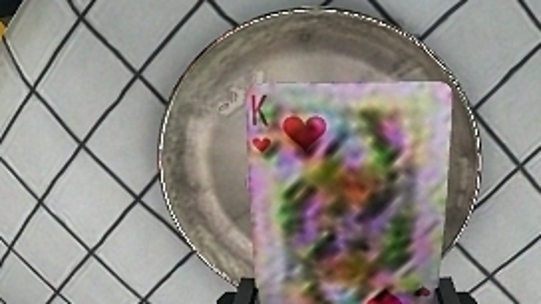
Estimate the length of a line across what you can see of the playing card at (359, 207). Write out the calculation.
Real span: about 5.6 cm
Opposite edges: (251, 207), (445, 207)
Span in pixels = 445 - 251 = 194 px
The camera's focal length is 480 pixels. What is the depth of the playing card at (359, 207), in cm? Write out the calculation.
Distance from the camera = focal length * real span / span in pixels = 480 * 5.6 / 194 = 13.9 cm
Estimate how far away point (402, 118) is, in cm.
12.8
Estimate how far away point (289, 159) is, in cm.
13.1
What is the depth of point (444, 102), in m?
0.127
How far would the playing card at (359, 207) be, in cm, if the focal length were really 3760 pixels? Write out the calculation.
Distance from the camera = focal length * real span / span in pixels = 3760 * 5.6 / 194 = 108.5 cm
